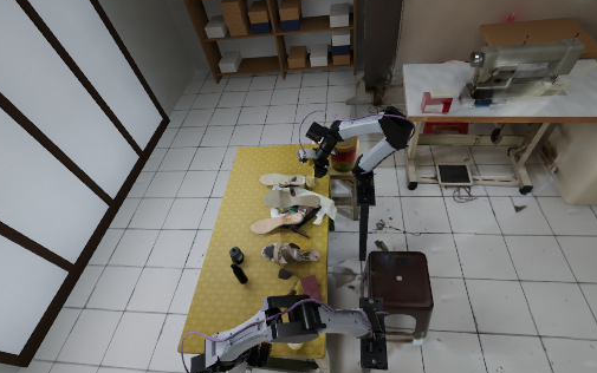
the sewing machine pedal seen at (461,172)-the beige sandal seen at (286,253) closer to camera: the beige sandal
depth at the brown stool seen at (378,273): 1.4m
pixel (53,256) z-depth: 2.0m
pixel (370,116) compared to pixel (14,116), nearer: pixel (370,116)
